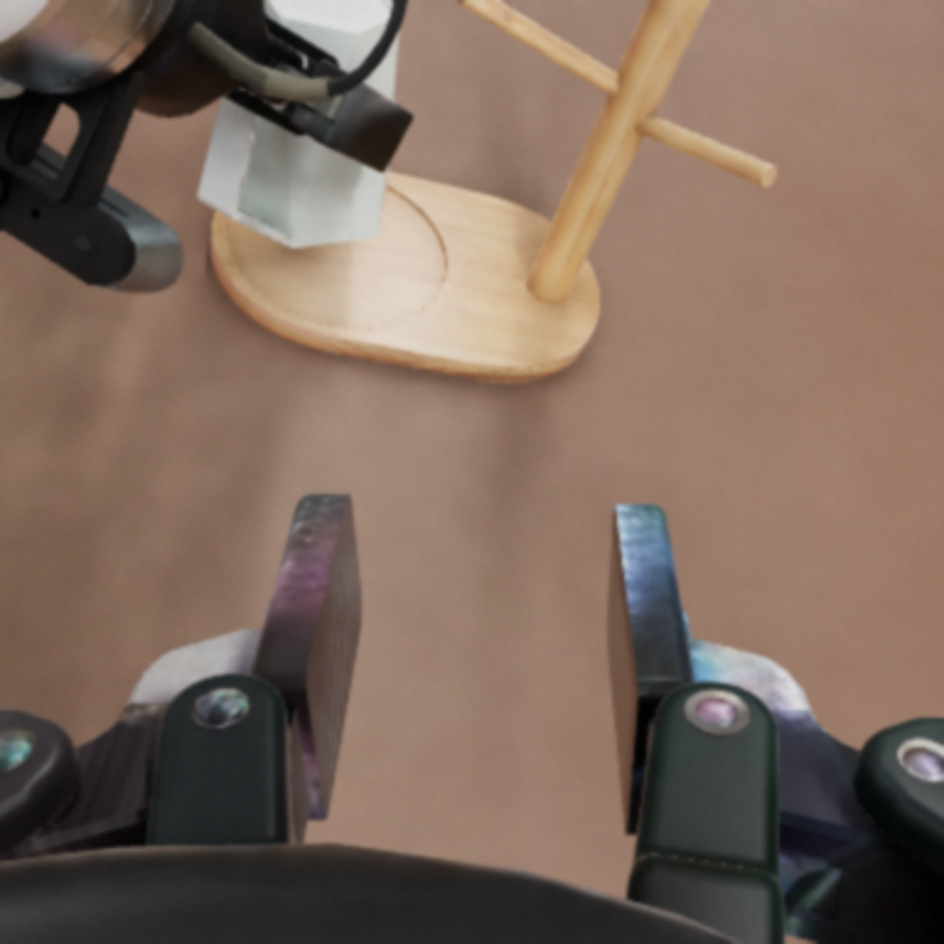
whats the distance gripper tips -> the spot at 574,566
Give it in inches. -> 16.0 in.
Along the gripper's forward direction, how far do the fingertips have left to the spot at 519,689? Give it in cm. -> 26.3 cm.
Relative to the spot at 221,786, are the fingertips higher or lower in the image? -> Higher.
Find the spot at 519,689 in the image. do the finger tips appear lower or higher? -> Higher.
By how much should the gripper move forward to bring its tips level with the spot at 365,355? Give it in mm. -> 411 mm.
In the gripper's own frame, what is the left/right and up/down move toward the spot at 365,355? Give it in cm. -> 7.4 cm left, 16.1 cm down.
